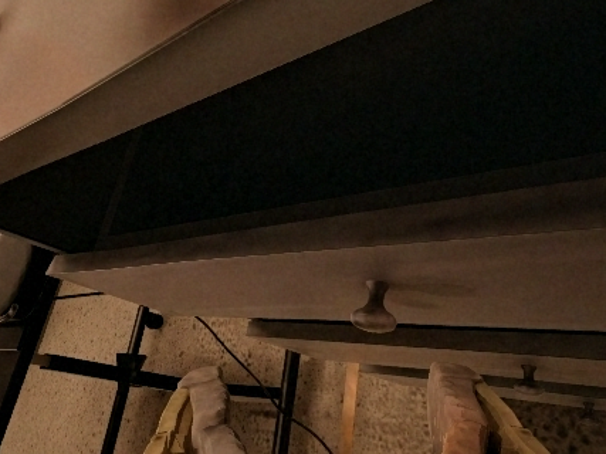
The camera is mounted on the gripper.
The spot at (x=281, y=229) sits 249 millimetres from the camera.
The spot at (x=571, y=450) sits 771 millimetres from the camera.
The spot at (x=500, y=369) sits 476 millimetres from the camera.
The spot at (x=240, y=90) sits 546 millimetres from the camera.
The spot at (x=318, y=53) sits 477 millimetres from the camera.
The spot at (x=278, y=309) sits 381 millimetres from the camera.
